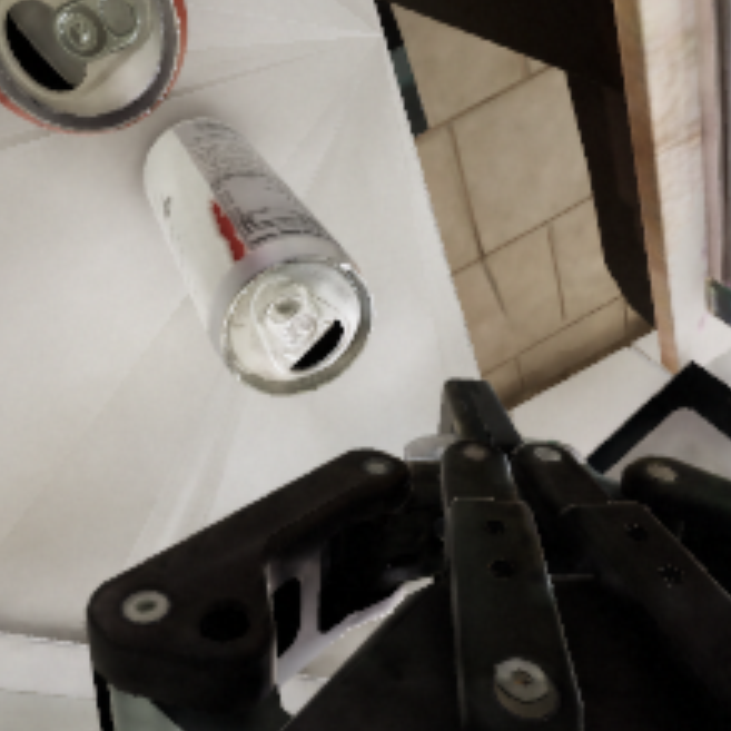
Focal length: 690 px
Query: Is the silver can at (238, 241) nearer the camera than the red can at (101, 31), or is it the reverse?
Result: The red can
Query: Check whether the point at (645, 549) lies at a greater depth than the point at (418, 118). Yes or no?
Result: No
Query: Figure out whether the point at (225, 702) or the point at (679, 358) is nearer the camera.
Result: The point at (225, 702)
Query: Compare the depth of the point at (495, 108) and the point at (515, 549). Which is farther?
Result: The point at (495, 108)
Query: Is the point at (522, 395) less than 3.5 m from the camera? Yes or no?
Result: Yes
